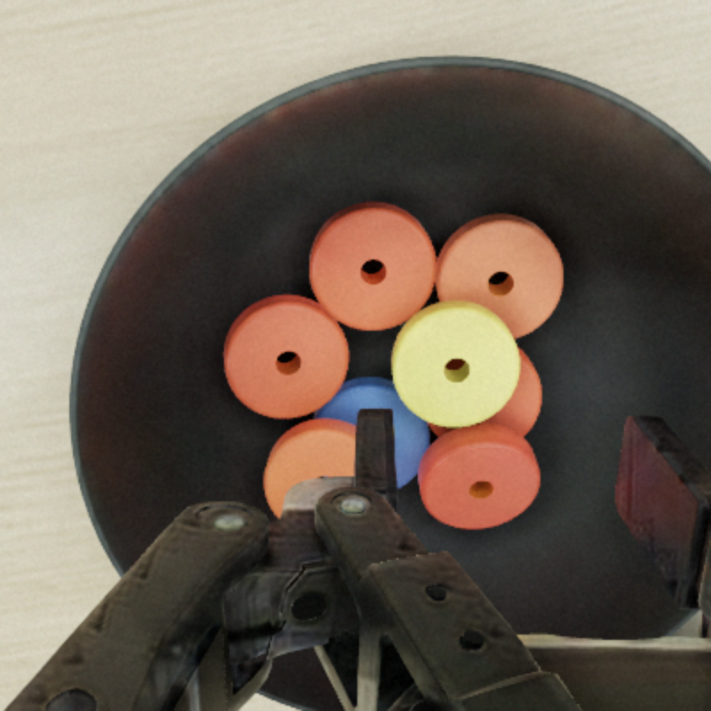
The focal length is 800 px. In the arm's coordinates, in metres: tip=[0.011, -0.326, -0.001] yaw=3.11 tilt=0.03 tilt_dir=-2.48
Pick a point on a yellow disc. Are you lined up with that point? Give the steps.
Yellow disc: at (473, 384)
Spot straight below the gripper: (462, 357)
Gap right in the picture ~ 0.004 m
Gap up in the picture ~ -0.008 m
Picture right, in the arm's axes = (cos(yaw), sin(yaw)) = (cos(3.11), sin(3.11)) = (-1.000, 0.032)
Picture up, in the arm's axes = (-sin(yaw), cos(yaw)) = (-0.032, -1.000)
Move = gap right * picture right + gap up * picture up = 0.004 * (-1.000, 0.032) + (-0.008) * (-0.032, -1.000) = (-0.004, 0.008) m
Target = tip + move = (0.011, -0.326) + (-0.004, 0.008) = (0.007, -0.318) m
Length of the move = sqrt((-0.004)**2 + 0.008**2) = 0.009 m
Lined up (within 0.02 m)? 0.009 < 0.02, so yes
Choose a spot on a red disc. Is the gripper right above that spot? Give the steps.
Red disc: at (507, 473)
Spot straight below the gripper: (462, 357)
Gap right in the picture ~ 0.016 m
Gap up in the picture ~ -0.037 m
Picture right, in the arm's axes = (cos(yaw), sin(yaw)) = (cos(3.11), sin(3.11)) = (-1.000, 0.032)
Picture up, in the arm's axes = (-sin(yaw), cos(yaw)) = (-0.032, -1.000)
Move = gap right * picture right + gap up * picture up = 0.016 * (-1.000, 0.032) + (-0.037) * (-0.032, -1.000) = (-0.015, 0.038) m
Target = tip + move = (0.011, -0.326) + (-0.015, 0.038) = (-0.004, -0.288) m
Length of the move = sqrt((-0.015)**2 + 0.038**2) = 0.041 m
Lined up (within 0.02 m)? 0.041 >= 0.02, so no
